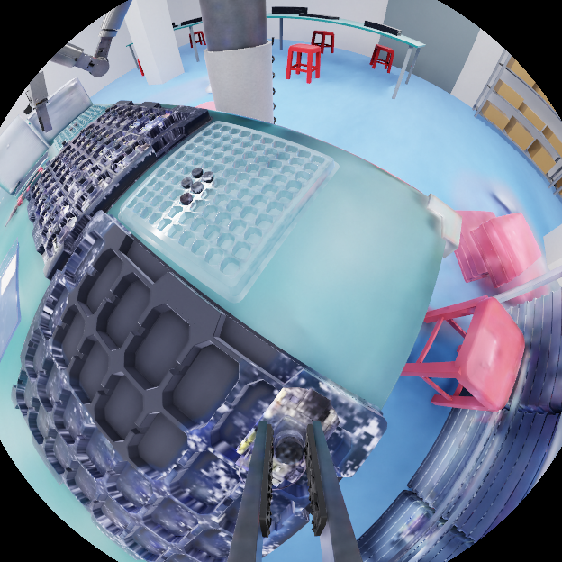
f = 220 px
**Question:** How far off is the red stool at [482, 354] from whoever took this picture?
**Answer:** 47.8cm.

**Question:** Estimate the distance between the camera and the black board tray at [158, 141].
**Answer:** 25.8cm.

**Question:** Quick sanity check: the spot at pixel [534, 301] more than 30cm out from the camera?
**Answer:** Yes.

**Question:** How far does the spot at pixel [289, 385] lie from the point of view of this shot?
**Answer:** 15.6cm.

**Question:** At what distance from the camera does the spot at pixel [187, 325] appear?
**Answer:** 18.6cm.

**Question:** For the spot at pixel [177, 331] and the spot at pixel [474, 425], which is farther from the camera?
**Answer:** The spot at pixel [474, 425].

**Question:** Find the depth of the spot at pixel [256, 37].
**Answer:** 26.1cm.

